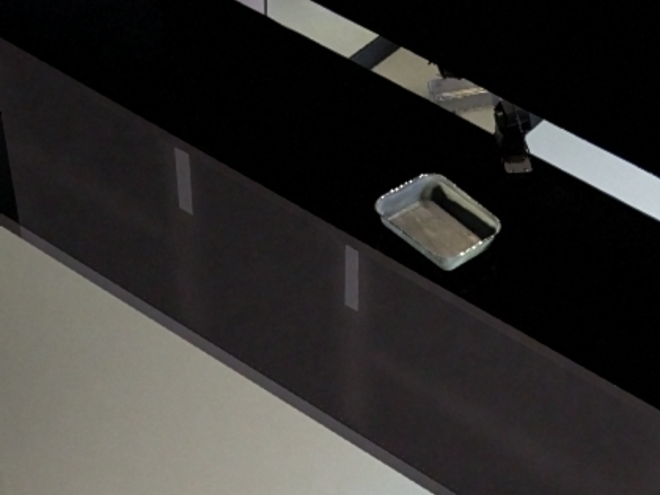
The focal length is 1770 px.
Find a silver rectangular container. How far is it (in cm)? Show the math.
Position in the image: (437, 200)
Endpoints: (397, 188), (482, 252)
Size in the image = √((482 - 397)² + (252 - 188)²) = 106 px
Actual size ≈ 28.7 cm
Depth = focal length · actual size / size in the image = 1770 · 28.7 / 106 = 479.2 cm
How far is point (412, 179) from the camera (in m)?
4.588
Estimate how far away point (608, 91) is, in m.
3.697
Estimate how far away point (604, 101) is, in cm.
372.1
